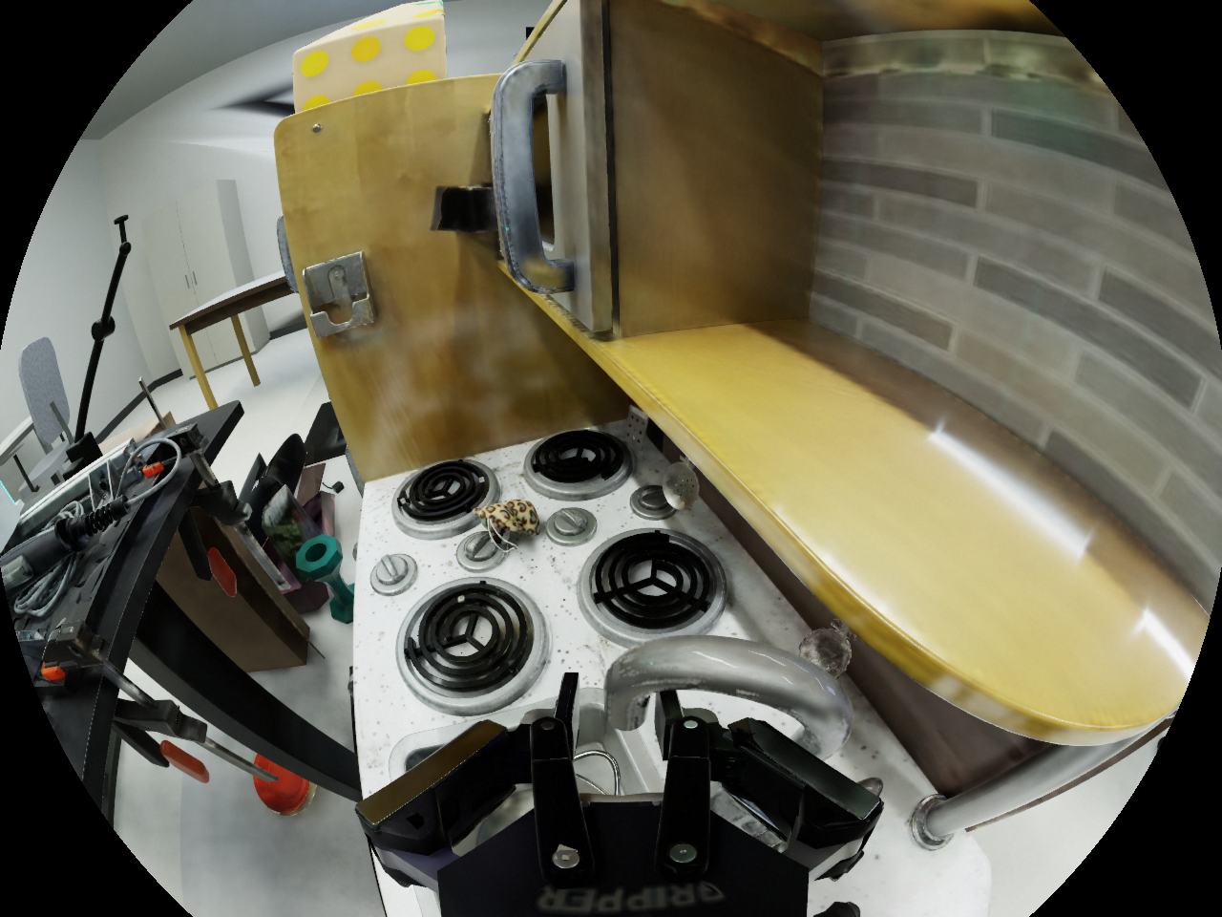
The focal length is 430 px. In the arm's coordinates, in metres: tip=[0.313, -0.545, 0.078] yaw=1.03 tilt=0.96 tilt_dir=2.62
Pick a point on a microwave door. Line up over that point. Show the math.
Microwave door: pixel (562, 256)
Going straight down, the gripper lands at: (617, 703)
Offset right in the image ≈ -0.022 m
Offset up in the image ≈ 0.148 m
Image right, in the arm's axes = (cos(yaw), sin(yaw)) = (cos(1.03), sin(1.03)) = (0.515, 0.857)
Image up, in the arm's axes = (-sin(yaw), cos(yaw)) = (-0.857, 0.515)
Move = offset right * image right + offset up * image up = -0.022 * (0.515, 0.857) + 0.148 * (-0.857, 0.515) = (-0.138, 0.057) m
New position = tip + move = (0.313, -0.545) + (-0.138, 0.057) = (0.175, -0.488) m
Distance to move = sqrt((-0.138)^2 + 0.057^2) = 0.149 m
Lined up before moving (within 0.02 m)? 0.149 >= 0.02, so no
